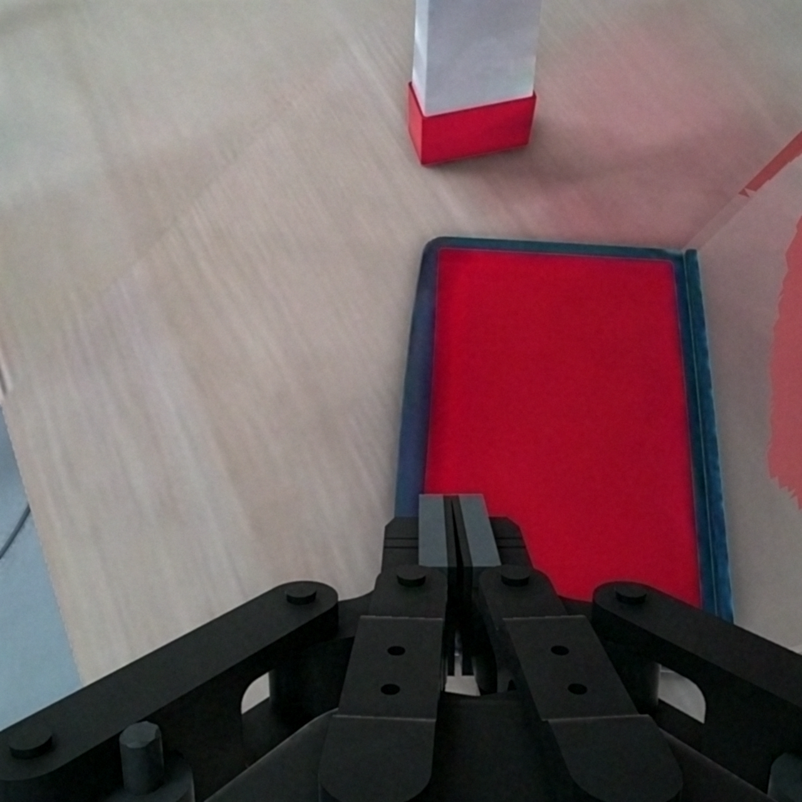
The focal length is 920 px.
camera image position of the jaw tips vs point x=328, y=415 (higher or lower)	Lower.
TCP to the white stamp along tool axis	5 inches.
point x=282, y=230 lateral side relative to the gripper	Left.
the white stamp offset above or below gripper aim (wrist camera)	4 inches up.
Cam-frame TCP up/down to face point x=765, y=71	Up.
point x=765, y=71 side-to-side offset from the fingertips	5 inches right.
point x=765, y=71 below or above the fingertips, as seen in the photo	Above.
